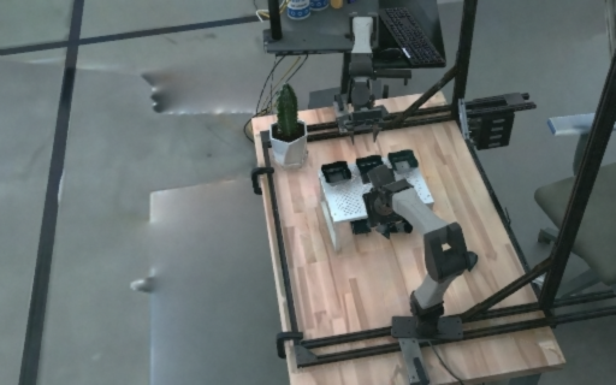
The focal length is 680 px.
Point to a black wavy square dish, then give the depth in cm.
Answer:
(331, 166), 220.9 cm

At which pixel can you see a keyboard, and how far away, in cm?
[397, 28], 291.4 cm

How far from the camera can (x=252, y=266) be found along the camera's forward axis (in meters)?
3.226

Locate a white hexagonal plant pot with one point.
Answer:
(284, 134)

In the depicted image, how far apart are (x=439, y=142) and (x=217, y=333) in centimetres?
128.2

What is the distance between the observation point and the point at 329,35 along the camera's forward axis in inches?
109.74

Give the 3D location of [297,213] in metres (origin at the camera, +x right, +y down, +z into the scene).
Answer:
(-0.035, 0.071, 2.318)

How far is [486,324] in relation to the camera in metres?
1.986

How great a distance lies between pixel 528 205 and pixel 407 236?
1397 millimetres

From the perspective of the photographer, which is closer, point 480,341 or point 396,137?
point 480,341

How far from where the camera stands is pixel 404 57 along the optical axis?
9.195 feet

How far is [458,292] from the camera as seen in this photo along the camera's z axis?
206.4 cm

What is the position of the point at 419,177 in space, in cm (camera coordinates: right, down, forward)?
(35.6, -4.8, 218.7)

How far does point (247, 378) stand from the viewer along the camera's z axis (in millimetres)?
2835

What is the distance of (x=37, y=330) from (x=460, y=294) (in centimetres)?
196.2

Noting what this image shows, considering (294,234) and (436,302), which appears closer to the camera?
(436,302)

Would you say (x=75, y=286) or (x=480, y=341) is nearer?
(x=480, y=341)

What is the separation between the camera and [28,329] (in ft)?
10.038

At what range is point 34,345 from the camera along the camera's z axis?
9.838 ft

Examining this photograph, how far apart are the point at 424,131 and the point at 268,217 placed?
0.691 m

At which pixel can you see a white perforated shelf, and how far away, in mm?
(327, 190), 2171 mm
